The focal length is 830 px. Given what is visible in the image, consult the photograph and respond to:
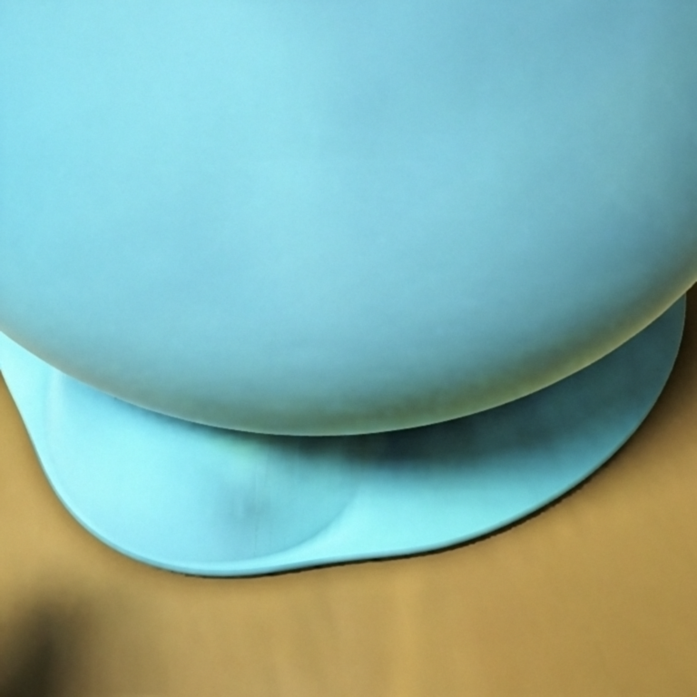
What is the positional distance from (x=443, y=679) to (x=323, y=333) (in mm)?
46

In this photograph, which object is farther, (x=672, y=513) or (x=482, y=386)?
(x=672, y=513)

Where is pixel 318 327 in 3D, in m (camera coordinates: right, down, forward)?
(-0.002, -0.002, 0.062)

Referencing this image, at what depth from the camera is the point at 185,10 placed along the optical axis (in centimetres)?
5.1

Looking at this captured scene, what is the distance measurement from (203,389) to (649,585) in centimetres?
5.8

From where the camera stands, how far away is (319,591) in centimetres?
9.4

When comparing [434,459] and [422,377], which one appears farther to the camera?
[434,459]

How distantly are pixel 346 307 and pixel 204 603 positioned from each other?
0.158ft

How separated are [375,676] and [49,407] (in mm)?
50

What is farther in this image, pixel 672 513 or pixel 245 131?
pixel 672 513

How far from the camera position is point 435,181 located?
5.6 centimetres

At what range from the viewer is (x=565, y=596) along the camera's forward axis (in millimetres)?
93

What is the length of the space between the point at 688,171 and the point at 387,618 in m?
0.056

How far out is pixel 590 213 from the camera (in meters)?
0.061

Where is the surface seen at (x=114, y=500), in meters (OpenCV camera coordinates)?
(-0.026, 0.017, 0.093)

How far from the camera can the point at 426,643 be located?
0.296 feet

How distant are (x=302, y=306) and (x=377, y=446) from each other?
0.119 feet

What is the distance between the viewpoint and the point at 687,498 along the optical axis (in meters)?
0.100

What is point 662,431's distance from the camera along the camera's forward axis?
10.6 centimetres

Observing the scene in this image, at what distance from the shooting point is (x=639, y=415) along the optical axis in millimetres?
103

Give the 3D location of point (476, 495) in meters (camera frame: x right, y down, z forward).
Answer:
(0.015, 0.017, 0.095)
